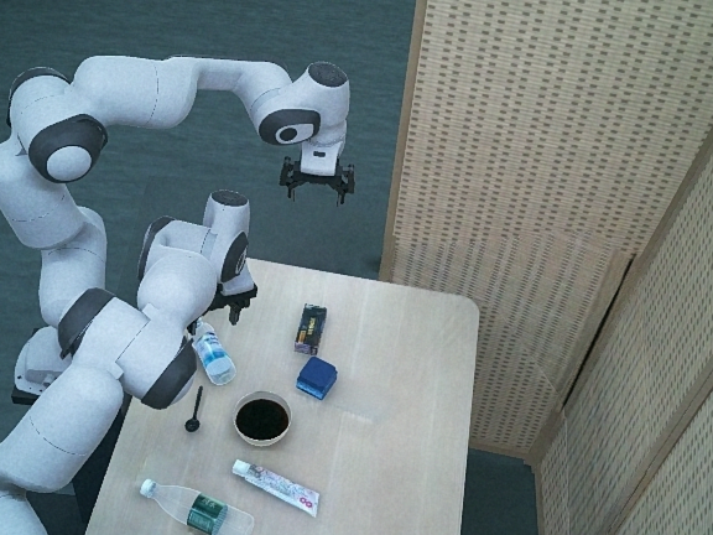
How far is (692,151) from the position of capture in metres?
1.967

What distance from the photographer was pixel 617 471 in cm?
217.3

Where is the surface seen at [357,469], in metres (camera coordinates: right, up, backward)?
(0.001, -0.407, -2.080)

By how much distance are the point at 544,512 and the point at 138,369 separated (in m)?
1.568

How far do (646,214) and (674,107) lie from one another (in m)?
0.286

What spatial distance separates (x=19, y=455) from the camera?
1.492m

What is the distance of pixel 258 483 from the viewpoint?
2020mm

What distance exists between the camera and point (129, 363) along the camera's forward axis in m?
1.527

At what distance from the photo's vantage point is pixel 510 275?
2352mm

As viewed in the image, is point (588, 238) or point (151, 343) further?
point (588, 238)

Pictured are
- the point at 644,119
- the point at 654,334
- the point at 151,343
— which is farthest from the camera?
the point at 654,334

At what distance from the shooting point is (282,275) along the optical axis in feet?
7.816

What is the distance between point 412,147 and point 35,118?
2.604 ft

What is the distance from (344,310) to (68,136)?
0.906 metres

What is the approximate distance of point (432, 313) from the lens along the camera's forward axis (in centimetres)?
235.0

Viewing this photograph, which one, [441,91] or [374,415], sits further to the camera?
[374,415]

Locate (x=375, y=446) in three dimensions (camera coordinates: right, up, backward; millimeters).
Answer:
(39, -366, -2118)
